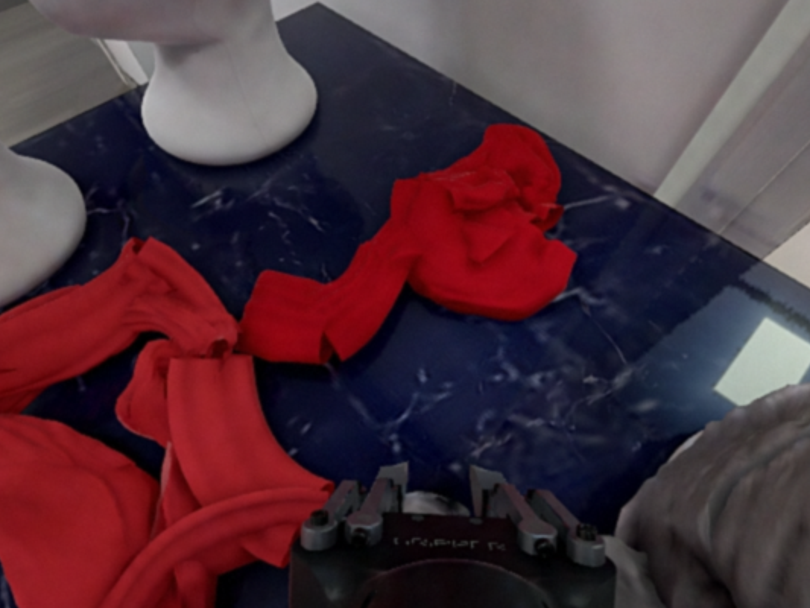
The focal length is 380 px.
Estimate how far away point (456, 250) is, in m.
0.268
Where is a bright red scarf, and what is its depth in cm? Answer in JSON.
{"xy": [467, 210], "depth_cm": 27.5}
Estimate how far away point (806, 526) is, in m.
0.129
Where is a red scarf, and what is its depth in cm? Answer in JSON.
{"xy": [69, 520], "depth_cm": 17.5}
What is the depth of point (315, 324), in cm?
24.4
